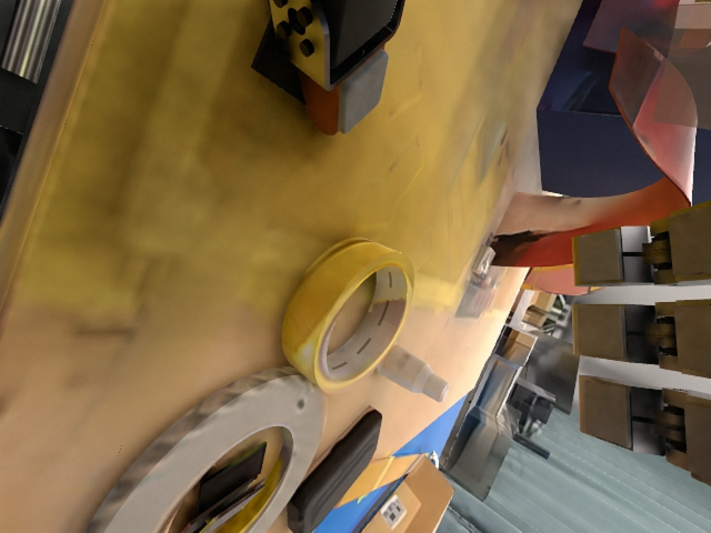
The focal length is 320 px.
Q1. What's the camera's distance to the yellow tape roll at pixel (351, 262)?
[a] 16.1 cm [b] 29.1 cm
A1. [a] 16.1 cm

Q2. Give me the direct distance from the spot at (318, 87) to the small white bottle at pixel (403, 365).
[a] 22.7 cm [b] 10.9 cm [c] 5.2 cm
A2. [a] 22.7 cm

Q3. Would you say the spot at (318, 87) lies more than 5.2 cm from where the camera is?
[a] No [b] Yes
A3. [b] Yes

